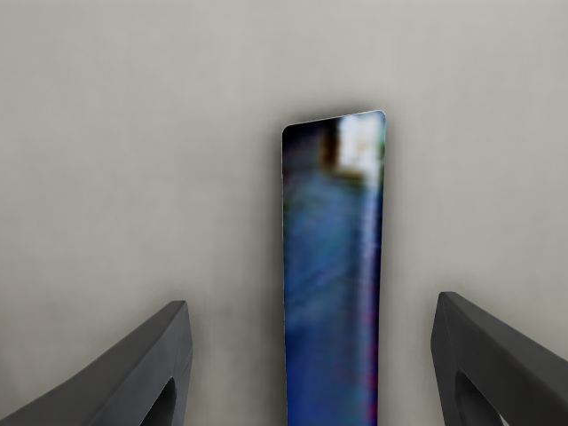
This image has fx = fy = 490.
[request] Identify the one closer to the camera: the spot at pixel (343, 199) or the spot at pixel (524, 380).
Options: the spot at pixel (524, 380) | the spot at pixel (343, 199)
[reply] the spot at pixel (524, 380)
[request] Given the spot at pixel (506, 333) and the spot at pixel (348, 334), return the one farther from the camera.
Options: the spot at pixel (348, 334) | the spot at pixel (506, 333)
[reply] the spot at pixel (348, 334)
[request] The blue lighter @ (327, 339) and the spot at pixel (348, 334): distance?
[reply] 0.4 cm
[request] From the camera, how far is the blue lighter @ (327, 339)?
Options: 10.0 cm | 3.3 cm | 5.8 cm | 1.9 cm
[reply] 10.0 cm
